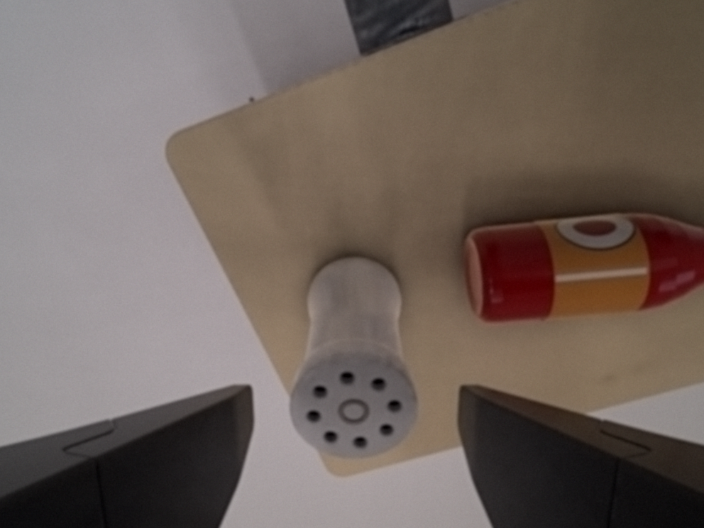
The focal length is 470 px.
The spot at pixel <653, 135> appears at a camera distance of 14 centimeters.
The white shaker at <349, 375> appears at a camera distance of 11 centimeters.
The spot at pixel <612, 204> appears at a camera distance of 14 centimeters.
